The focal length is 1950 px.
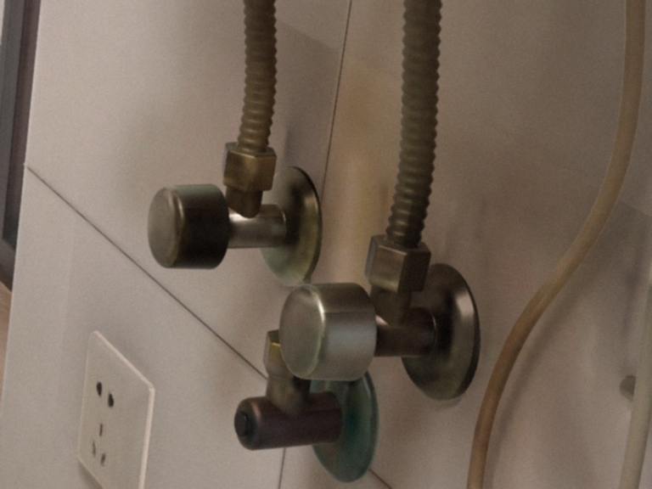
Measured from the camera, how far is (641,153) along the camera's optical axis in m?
0.672

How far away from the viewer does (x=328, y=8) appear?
861 mm

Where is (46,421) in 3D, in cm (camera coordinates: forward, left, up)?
(118.1, 17.0, -10.7)

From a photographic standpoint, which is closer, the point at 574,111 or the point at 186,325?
the point at 574,111

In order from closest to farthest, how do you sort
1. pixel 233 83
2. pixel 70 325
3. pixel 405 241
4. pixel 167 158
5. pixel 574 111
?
pixel 574 111
pixel 405 241
pixel 233 83
pixel 167 158
pixel 70 325

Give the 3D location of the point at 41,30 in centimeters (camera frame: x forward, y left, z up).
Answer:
(117.1, 17.1, 12.9)

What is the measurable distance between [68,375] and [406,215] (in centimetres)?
44.3

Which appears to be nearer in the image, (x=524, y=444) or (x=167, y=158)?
(x=524, y=444)

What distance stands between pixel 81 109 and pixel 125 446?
7.88 inches

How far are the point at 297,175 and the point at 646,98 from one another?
0.817 ft

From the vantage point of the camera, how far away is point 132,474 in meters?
1.055

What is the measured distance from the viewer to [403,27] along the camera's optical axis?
2.396ft

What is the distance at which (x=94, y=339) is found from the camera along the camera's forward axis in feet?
3.609

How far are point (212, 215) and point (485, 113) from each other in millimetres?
155

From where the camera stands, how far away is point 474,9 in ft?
2.495

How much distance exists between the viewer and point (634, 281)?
67.8 centimetres

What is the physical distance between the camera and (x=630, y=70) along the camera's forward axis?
0.635 meters
